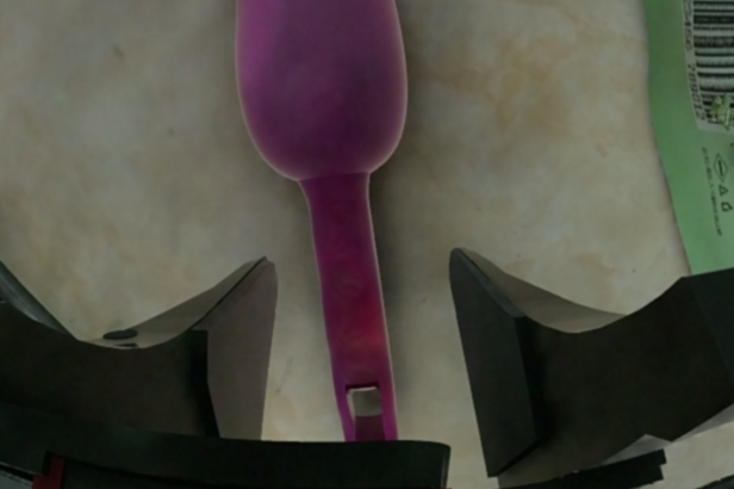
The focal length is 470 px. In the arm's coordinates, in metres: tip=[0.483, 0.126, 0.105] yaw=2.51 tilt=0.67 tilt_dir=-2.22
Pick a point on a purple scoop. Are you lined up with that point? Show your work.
Purple scoop: at (317, 99)
Going straight down, the gripper lands at: (363, 233)
Error right in the picture ≈ -0.010 m
Error up in the picture ≈ 0.044 m
Picture right, in the arm's axes = (cos(yaw), sin(yaw)) = (cos(2.51), sin(2.51)) = (-0.807, 0.590)
Picture up, in the arm's axes = (-sin(yaw), cos(yaw)) = (-0.590, -0.807)
Move = error right × picture right + error up × picture up = -0.010 × (-0.807, 0.590) + 0.044 × (-0.590, -0.807) = (-0.018, -0.041) m
Target = tip + move = (0.483, 0.126) + (-0.018, -0.041) = (0.465, 0.085) m
Distance to move = √((-0.018)² + (-0.041)²) = 0.045 m
Lined up (within 0.02 m)? 0.045 ≥ 0.02, so no
